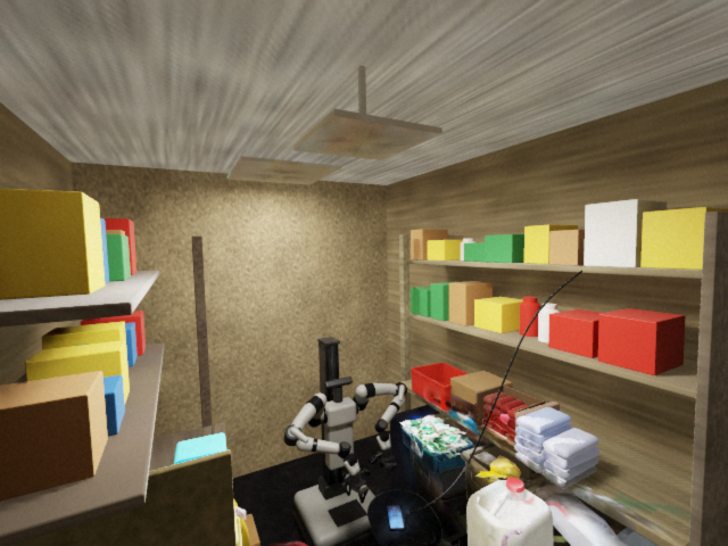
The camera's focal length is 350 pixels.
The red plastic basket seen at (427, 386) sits 6.9 feet from the camera.
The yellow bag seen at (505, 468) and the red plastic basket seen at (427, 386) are 2.0 feet apart.
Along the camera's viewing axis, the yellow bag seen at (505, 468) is 5.2 feet out.
